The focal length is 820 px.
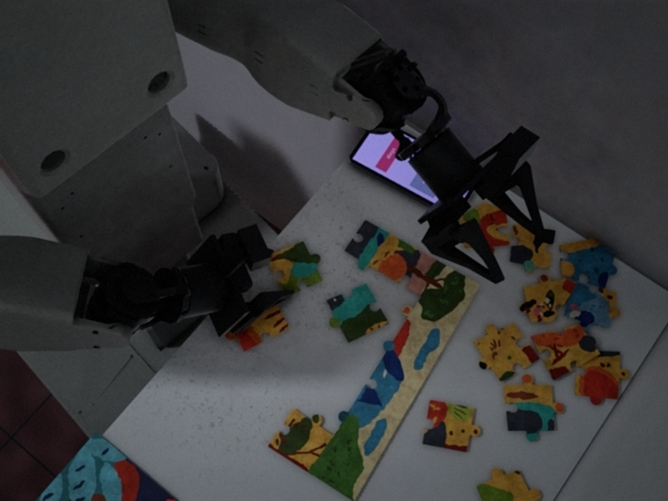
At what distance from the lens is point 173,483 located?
36.62 inches

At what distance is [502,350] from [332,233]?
10.13 inches

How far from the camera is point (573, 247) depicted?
104.9 centimetres

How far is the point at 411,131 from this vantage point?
3.651ft

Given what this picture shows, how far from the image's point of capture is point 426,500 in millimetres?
928

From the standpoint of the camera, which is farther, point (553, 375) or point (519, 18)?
point (553, 375)

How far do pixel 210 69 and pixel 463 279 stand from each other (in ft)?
2.151

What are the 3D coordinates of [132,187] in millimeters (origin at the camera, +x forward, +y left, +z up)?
(978, 240, 75)

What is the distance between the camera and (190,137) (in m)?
1.544

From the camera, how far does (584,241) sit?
1.052 meters

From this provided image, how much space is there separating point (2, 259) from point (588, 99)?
0.622 m

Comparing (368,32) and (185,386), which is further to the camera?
(185,386)

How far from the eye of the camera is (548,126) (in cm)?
94.0

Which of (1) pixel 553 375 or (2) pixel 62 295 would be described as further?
(1) pixel 553 375

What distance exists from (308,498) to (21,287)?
387mm

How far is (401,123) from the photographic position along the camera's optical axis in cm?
87.1

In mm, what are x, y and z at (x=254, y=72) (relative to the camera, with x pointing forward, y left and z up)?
(901, 87, 194)
